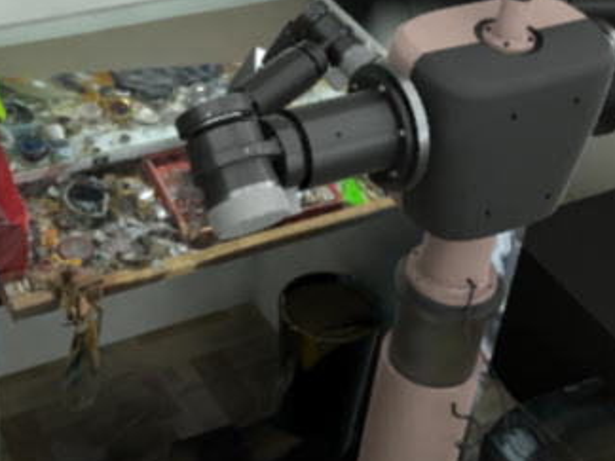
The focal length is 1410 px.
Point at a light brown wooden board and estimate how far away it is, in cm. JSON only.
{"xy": [198, 262], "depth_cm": 226.1}
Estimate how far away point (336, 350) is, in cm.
280.8
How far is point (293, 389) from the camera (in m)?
2.910
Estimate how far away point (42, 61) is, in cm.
245.3
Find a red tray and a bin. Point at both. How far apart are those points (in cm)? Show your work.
Red tray: pixel (198, 236), depth ≈ 228.4 cm
Bin: pixel (329, 368), depth ≈ 284.3 cm
Difference across the image ≈ 33.8 cm
Depth difference = 284.3 - 228.4 = 55.9 cm
Straight-line distance = √(difference across the image² + depth difference²) = √(33.8² + 55.9²) = 65.3 cm
